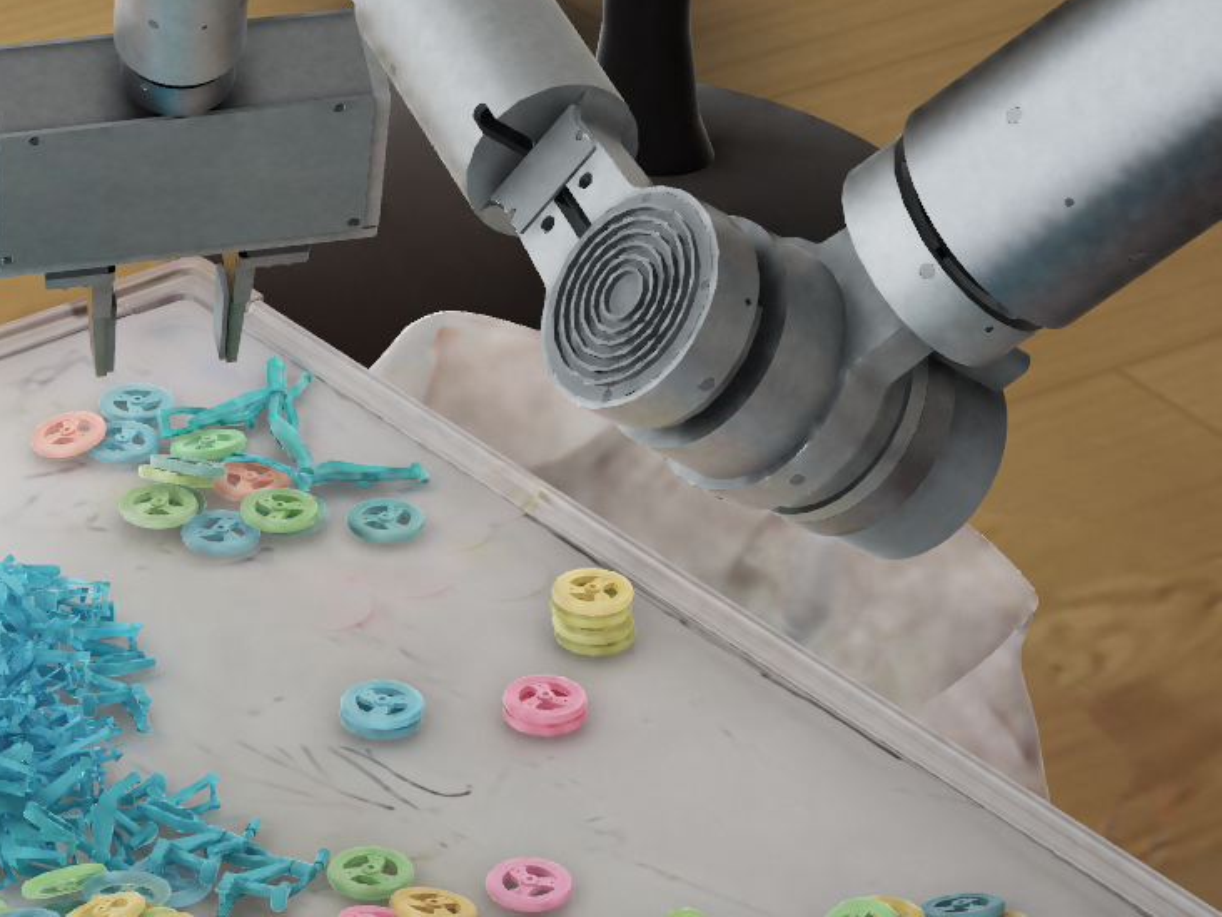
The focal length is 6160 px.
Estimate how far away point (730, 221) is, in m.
1.907
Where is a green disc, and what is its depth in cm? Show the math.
Location: (344, 884)
Opposite edges: (327, 873), (413, 873)
Span in pixels = 413 − 327 = 86 px
Physical span ≈ 3.0 cm
Distance from the camera = focal length × physical span ÷ span in pixels = 6160 × 3.0 ÷ 86 = 214.9 cm
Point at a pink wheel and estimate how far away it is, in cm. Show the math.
Location: (578, 695)
Opposite edges: (504, 699), (587, 699)
Span in pixels = 587 − 504 = 83 px
Physical span ≈ 3.0 cm
Distance from the camera = focal length × physical span ÷ span in pixels = 6160 × 3.0 ÷ 83 = 222.7 cm
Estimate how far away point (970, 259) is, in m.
1.865
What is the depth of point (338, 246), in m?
3.581
